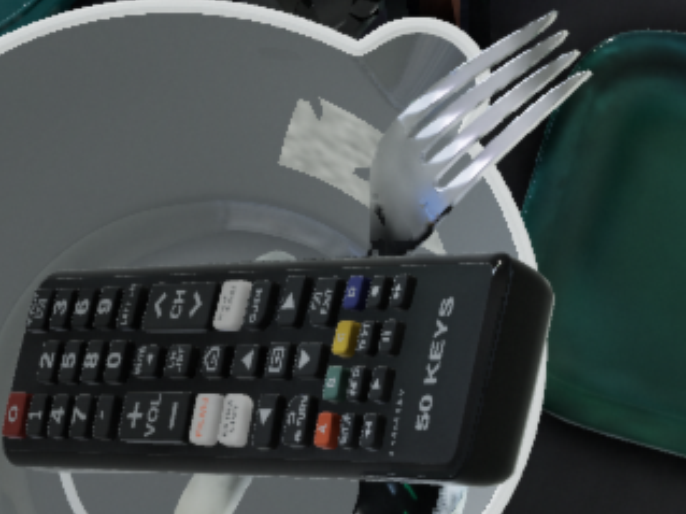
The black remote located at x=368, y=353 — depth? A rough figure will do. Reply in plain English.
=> The black remote located at x=368, y=353 sits 28in from the camera.
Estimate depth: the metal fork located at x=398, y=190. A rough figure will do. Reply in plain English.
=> The metal fork located at x=398, y=190 lies at roughly 28in from the camera.
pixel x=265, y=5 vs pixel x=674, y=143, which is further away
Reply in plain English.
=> Of pixel x=265, y=5 and pixel x=674, y=143, the more distant from the viewpoint is pixel x=674, y=143.
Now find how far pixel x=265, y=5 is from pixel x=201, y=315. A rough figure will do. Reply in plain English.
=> The real-world distance between pixel x=201, y=315 and pixel x=265, y=5 is approximately 3in.
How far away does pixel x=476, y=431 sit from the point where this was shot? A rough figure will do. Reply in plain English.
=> The depth of pixel x=476, y=431 is 27in.
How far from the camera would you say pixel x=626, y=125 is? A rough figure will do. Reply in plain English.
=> The camera depth at pixel x=626, y=125 is 33in.
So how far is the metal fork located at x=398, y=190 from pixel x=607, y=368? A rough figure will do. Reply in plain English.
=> The metal fork located at x=398, y=190 and pixel x=607, y=368 are 5in apart.
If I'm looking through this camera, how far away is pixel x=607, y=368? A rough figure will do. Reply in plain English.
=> The picture puts pixel x=607, y=368 at a depth of 32in.
